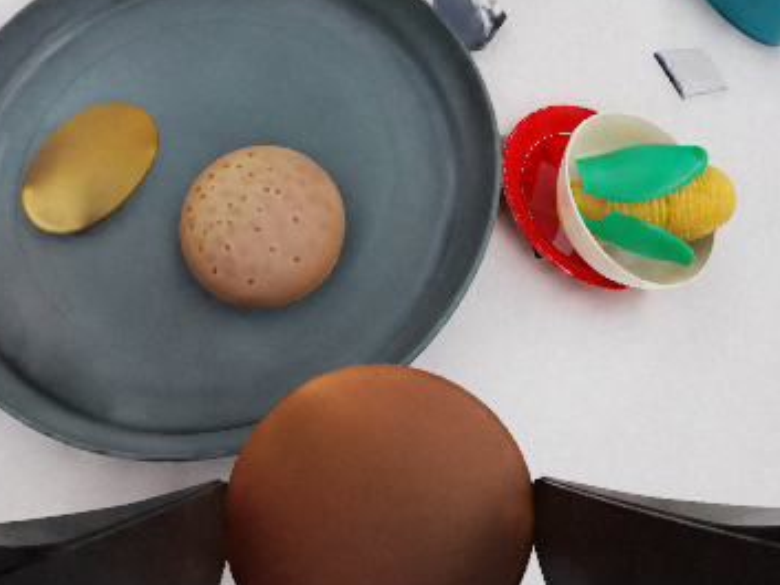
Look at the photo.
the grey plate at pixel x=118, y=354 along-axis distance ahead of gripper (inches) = 3.2
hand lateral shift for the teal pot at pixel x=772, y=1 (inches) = right 11.4
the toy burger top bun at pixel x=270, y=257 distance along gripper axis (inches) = 3.8
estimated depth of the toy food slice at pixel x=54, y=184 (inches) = 8.1
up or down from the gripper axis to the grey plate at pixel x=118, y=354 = down
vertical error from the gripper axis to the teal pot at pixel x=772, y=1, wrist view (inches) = up 5.6
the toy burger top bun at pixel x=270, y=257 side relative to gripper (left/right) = left
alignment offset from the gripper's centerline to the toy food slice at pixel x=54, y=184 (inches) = left 5.4 / up 1.2
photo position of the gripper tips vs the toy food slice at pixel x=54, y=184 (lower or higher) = lower
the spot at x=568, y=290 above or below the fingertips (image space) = above
